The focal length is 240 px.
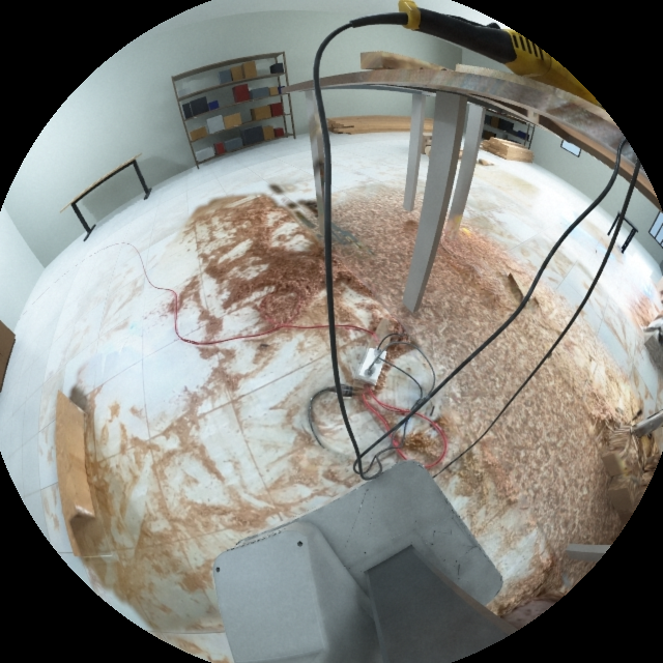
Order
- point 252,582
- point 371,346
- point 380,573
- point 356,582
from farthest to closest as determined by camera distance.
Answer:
point 371,346 → point 356,582 → point 380,573 → point 252,582

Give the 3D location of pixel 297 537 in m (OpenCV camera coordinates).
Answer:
(-0.059, 0.357, 0.313)

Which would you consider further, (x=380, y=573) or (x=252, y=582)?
(x=380, y=573)

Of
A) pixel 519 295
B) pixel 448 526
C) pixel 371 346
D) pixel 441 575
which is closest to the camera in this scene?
pixel 441 575

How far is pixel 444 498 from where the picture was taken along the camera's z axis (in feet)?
1.360

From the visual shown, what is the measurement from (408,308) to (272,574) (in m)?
1.017

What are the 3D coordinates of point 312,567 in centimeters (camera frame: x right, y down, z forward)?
(-3.1, 38.0, 25.9)

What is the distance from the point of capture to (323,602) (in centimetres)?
20.2

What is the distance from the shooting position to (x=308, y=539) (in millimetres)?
312

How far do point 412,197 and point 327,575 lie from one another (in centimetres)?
185.6

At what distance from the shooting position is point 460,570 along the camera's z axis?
0.300 m

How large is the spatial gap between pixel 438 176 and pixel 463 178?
2.398 feet

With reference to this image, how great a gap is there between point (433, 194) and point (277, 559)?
36.96 inches

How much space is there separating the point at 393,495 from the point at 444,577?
0.247 metres

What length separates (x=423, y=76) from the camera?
0.239 m

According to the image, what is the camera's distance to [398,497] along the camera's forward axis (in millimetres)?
431

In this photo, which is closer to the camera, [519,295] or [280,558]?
[280,558]

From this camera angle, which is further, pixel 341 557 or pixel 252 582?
pixel 341 557

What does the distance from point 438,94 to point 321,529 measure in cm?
106.1

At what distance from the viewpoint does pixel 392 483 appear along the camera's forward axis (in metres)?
0.453

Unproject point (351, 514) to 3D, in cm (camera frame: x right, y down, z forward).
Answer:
(4.4, 39.4, 41.9)

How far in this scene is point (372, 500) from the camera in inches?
17.08

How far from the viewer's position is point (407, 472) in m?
0.463
